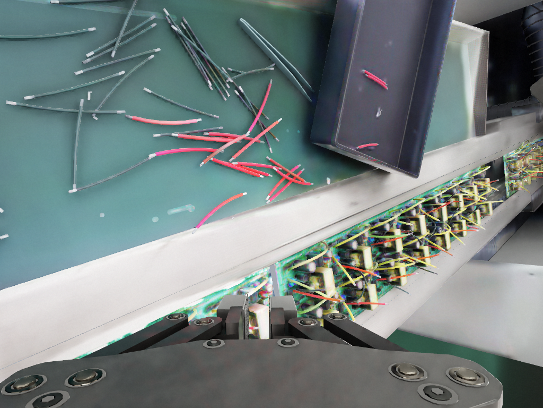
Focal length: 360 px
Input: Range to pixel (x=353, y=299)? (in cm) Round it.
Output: 37 centimetres.
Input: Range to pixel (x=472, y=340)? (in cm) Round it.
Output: 101 centimetres.
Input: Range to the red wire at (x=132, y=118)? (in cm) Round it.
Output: 21 centimetres.
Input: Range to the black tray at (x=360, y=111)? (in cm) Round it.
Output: 34 centimetres.
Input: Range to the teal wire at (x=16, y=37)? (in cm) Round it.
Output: 17 centimetres.
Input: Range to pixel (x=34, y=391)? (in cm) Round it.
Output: 6 centimetres.
